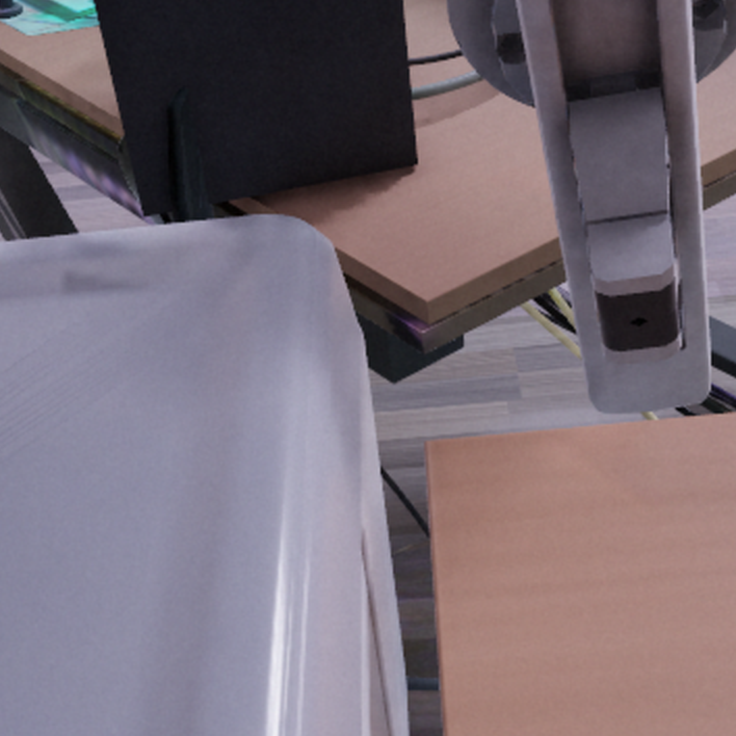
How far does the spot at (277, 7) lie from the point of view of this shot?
Around 617 mm.
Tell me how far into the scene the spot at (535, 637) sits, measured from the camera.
Around 219 mm.
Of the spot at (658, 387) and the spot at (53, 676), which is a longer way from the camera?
The spot at (658, 387).
